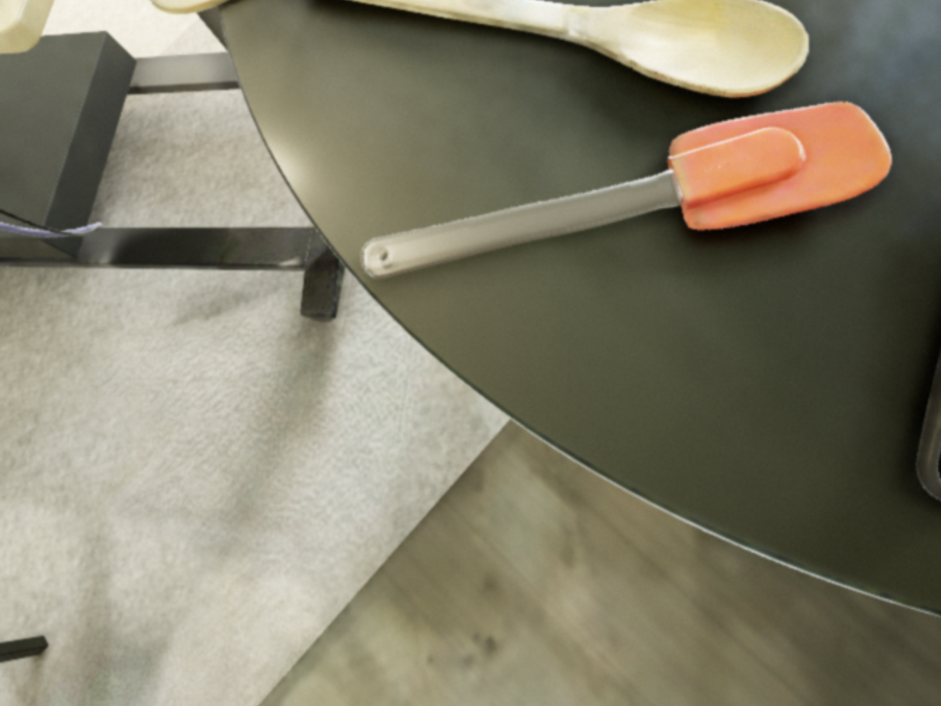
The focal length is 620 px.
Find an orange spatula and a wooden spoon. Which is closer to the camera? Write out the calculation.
Orange spatula: at (781, 166), depth: about 29.1 cm
Wooden spoon: at (660, 34), depth: about 33.5 cm
Depths: 29.1 < 33.5
Answer: orange spatula
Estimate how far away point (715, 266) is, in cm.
29.7
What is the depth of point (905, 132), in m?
0.299
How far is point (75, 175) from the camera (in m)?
1.221
